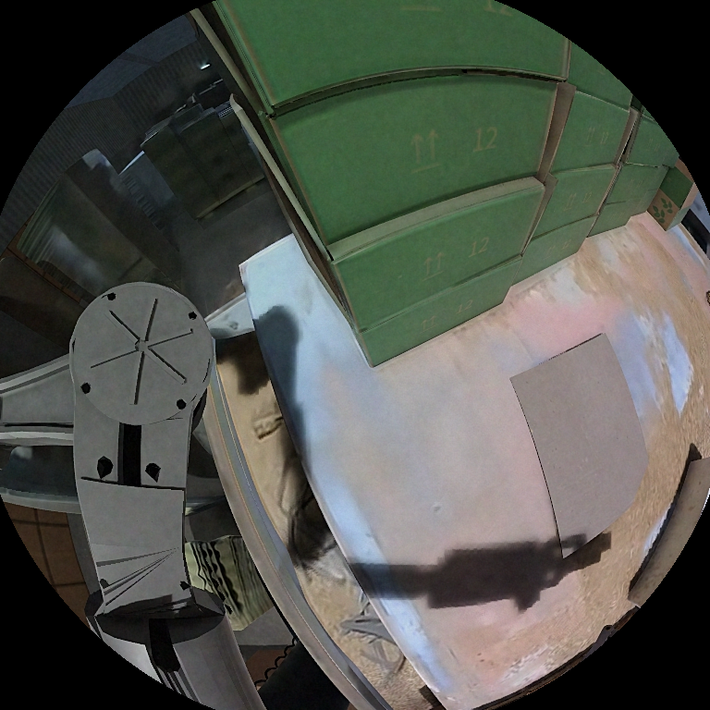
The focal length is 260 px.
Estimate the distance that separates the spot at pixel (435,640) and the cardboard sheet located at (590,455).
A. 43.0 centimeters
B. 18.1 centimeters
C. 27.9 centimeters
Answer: C
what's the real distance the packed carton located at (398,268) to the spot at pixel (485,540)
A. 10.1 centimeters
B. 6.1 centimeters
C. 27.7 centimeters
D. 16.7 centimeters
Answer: C
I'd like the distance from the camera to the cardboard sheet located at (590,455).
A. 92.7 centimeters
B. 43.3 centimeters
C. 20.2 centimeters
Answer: C
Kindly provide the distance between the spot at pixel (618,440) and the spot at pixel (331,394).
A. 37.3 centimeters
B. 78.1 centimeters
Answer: A
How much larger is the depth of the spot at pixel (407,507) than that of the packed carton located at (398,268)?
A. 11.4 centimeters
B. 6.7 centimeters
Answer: B
